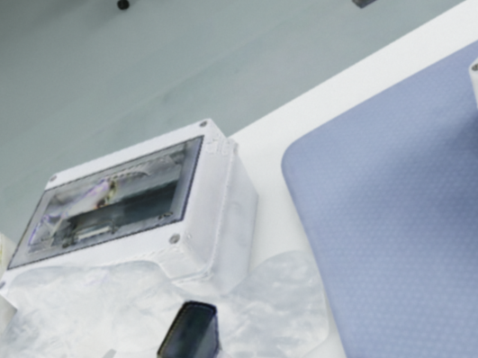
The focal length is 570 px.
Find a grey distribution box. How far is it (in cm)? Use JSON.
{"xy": [184, 210], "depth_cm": 42.5}
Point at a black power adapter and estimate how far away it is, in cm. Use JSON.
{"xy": [181, 347], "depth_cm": 38.3}
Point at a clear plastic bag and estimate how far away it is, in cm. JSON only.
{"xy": [273, 326], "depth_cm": 41.4}
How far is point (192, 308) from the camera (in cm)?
40.3
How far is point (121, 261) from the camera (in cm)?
42.3
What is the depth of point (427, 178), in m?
0.411
